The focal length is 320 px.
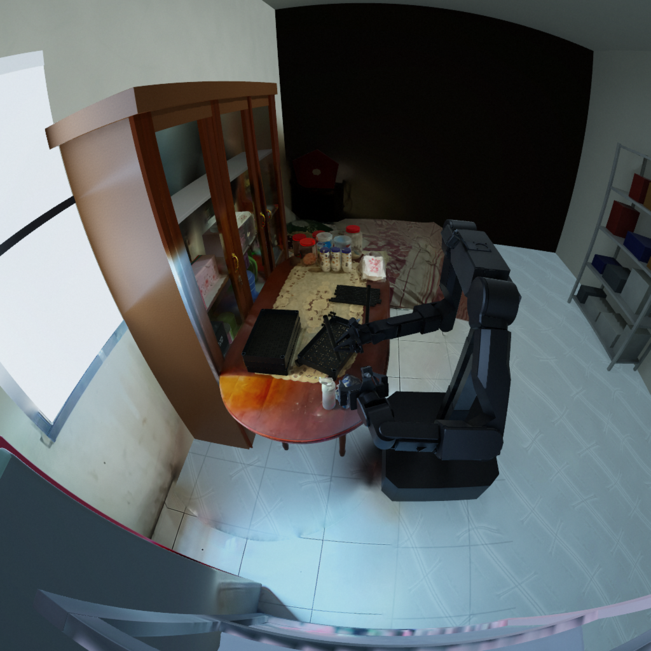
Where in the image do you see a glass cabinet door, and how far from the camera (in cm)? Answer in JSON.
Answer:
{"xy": [188, 274], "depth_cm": 107.0}

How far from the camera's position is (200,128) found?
1004 millimetres

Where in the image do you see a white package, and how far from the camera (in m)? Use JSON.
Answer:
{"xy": [368, 272], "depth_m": 1.856}

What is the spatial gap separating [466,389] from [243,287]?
1.168 metres

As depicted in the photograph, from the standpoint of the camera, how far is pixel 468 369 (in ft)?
3.806

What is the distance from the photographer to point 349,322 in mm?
1158

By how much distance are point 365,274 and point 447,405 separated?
2.889 feet

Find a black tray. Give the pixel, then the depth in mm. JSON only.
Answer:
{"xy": [254, 331], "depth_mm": 1454}

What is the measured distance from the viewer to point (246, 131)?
1400mm

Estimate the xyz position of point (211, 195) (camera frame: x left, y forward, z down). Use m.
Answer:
(0.471, 1.197, -0.537)

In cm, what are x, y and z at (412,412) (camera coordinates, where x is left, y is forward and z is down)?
(-48.6, 171.2, 48.6)

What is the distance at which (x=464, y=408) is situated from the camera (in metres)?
1.290

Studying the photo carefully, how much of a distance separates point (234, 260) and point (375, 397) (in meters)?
0.992

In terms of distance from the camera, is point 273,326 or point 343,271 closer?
point 273,326

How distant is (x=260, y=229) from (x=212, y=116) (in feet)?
2.609

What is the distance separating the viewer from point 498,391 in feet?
2.330

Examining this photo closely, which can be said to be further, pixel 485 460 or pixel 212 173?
pixel 212 173

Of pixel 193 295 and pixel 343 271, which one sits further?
pixel 343 271

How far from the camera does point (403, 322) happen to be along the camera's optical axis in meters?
1.208

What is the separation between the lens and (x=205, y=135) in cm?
103.5
